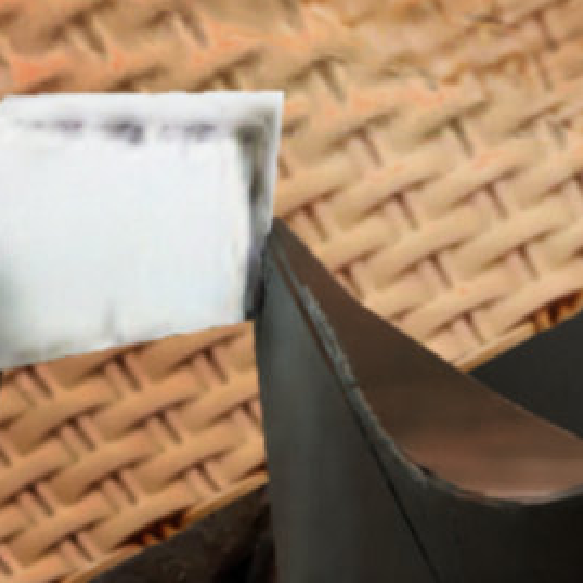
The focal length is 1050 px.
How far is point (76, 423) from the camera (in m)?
0.24
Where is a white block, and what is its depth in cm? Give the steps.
Pixel: (109, 219)
Opposite edges: (132, 93), (136, 342)
Size in pixels = √((136 − 132)² + (342 − 93)²) = 249 px
Real size ≈ 3.4 cm
Depth = focal length × real size ÷ size in pixels = 1050 × 3.4 ÷ 249 = 14.3 cm
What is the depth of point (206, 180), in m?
0.14
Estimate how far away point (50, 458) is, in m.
0.24
